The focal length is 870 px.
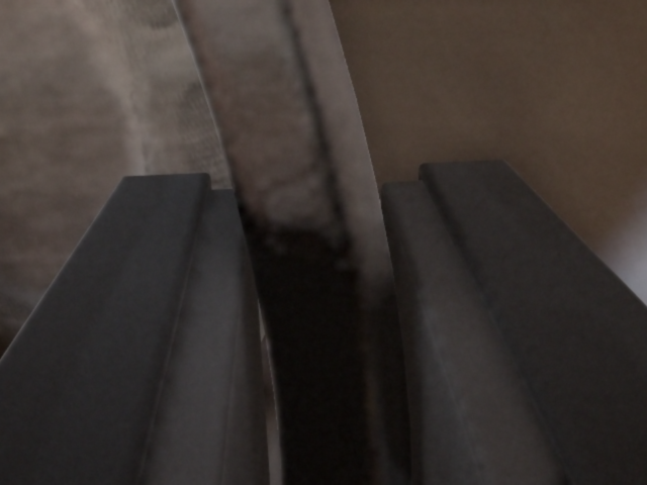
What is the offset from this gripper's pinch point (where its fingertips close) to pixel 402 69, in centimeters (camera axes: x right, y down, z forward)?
(0.9, -2.7, 2.9)

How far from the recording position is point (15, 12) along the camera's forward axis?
0.398ft

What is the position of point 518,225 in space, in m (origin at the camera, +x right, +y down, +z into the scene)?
(0.012, -0.001, 0.052)

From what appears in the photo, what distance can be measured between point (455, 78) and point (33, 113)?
65 mm

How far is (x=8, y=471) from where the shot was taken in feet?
0.10

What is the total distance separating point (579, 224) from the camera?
0.312 feet

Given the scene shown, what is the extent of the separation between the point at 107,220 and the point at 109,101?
6.7 cm

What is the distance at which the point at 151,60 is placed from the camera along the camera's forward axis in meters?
0.11

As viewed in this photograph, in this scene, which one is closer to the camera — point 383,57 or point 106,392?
point 106,392

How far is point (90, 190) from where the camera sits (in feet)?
0.41

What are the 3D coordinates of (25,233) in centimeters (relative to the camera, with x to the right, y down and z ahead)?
(-4.7, -0.1, 13.7)

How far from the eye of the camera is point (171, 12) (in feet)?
0.36

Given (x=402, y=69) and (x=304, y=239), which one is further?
(x=402, y=69)

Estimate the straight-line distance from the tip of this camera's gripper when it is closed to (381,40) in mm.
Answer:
43

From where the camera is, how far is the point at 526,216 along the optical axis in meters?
0.05

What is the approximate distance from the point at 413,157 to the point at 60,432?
0.07 metres

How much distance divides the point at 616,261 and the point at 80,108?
0.07 m

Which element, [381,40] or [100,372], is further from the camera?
[381,40]

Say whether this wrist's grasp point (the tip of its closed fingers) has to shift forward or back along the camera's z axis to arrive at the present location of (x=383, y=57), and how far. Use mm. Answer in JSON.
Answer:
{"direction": "forward", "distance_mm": 30}

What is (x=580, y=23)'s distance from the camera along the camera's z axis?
0.288 ft

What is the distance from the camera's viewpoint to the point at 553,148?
93mm

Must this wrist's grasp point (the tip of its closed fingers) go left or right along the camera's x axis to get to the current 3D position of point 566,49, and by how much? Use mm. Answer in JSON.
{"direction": "right", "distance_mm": 25}

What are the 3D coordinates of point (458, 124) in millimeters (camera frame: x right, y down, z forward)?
(15, -13, 98)

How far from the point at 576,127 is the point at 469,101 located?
1.2 cm

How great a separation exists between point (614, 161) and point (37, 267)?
91 millimetres
